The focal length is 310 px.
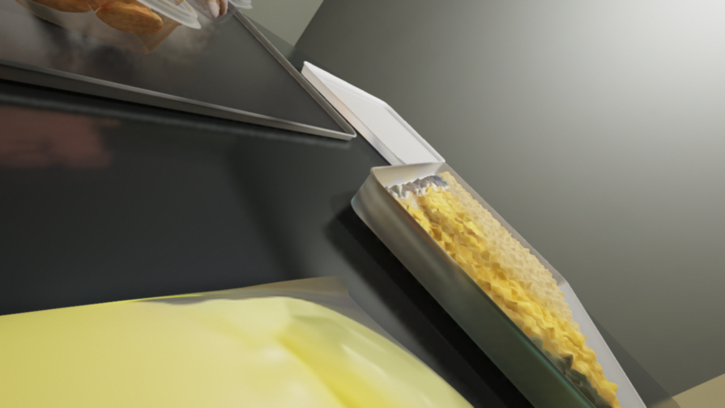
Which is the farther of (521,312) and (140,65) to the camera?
(521,312)

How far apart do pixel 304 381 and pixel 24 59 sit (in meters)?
0.229

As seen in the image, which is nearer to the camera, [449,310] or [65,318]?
[65,318]

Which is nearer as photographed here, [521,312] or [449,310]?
[449,310]

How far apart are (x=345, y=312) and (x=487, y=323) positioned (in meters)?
0.174

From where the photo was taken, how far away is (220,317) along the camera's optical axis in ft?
0.321

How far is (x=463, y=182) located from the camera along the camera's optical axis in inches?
32.46

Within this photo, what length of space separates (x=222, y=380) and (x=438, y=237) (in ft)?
1.012

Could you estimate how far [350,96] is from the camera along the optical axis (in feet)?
2.728

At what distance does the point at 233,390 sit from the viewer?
0.074m

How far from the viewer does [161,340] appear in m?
0.075

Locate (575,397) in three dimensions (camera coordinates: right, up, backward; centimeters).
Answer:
(18.2, -16.5, -26.2)

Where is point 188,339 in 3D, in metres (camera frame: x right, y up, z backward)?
(-0.045, -0.035, -0.080)

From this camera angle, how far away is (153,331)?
0.252 ft

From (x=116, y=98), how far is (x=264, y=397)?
0.215 m

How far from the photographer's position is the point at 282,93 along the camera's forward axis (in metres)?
0.443

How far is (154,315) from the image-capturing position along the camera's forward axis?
0.085m
